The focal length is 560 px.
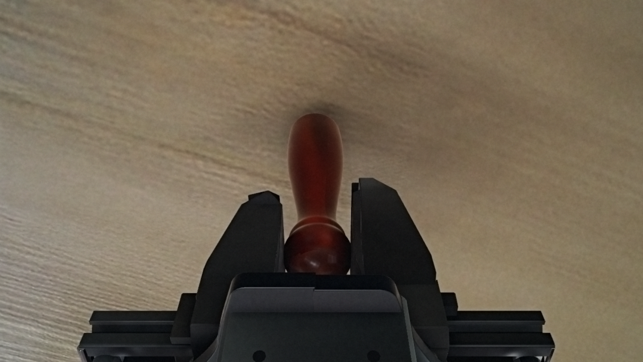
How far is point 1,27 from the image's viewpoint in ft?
0.625

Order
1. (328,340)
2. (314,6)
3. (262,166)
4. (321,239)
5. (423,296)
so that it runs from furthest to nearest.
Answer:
1. (262,166)
2. (314,6)
3. (321,239)
4. (423,296)
5. (328,340)

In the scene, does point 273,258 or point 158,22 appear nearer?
point 273,258

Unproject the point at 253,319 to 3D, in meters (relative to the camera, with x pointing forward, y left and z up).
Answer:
(0.084, 0.010, -0.021)

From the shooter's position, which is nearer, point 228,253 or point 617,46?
point 228,253

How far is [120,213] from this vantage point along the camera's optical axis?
9.37 inches

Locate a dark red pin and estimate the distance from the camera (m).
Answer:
(315, 166), 0.172 m

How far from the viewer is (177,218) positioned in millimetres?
240

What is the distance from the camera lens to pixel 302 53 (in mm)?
196

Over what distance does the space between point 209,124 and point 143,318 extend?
0.104m

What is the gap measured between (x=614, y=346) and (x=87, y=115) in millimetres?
274

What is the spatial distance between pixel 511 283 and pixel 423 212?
62 millimetres

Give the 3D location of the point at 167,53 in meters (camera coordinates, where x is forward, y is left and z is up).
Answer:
(0.196, 0.054, 0.045)

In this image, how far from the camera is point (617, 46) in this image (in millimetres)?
194

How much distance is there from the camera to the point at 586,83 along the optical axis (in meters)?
0.202

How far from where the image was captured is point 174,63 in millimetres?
198

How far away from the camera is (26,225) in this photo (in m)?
0.242

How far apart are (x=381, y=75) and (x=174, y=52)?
73 mm
